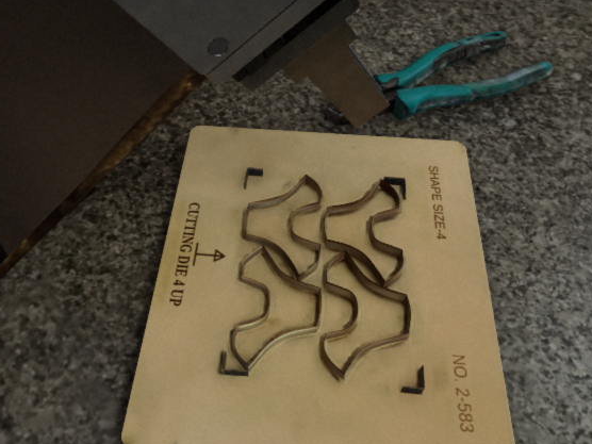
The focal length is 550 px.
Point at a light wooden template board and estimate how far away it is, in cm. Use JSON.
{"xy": [364, 327], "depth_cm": 26.9}
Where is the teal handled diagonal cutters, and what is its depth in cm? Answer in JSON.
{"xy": [401, 93], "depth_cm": 37.4}
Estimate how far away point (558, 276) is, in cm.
30.7
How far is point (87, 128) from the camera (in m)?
1.783
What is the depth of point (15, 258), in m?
0.361
